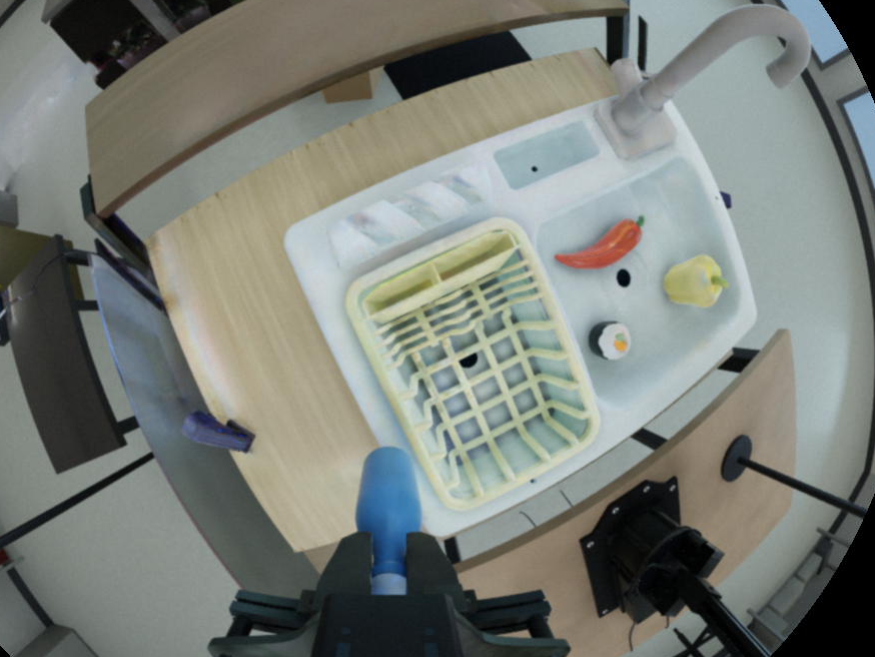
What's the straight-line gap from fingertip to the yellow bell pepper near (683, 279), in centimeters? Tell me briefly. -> Looks like 32.2 cm.
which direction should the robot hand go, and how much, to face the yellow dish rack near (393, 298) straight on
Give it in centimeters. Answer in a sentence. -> Move the gripper 0.3 cm right and 10.3 cm up.
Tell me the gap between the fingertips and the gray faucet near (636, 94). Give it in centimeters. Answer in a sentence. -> I'd put it at 31.9 cm.
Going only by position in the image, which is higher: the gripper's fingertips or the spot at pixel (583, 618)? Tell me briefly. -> In the image, the gripper's fingertips appear higher than the spot at pixel (583, 618).
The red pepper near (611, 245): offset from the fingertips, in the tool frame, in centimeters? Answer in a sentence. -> The TCP reaches the red pepper near (611, 245) after a tool-frame translation of 19.4 cm right, 15.0 cm up and 15.0 cm forward.
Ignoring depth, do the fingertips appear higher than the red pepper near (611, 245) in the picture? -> No.
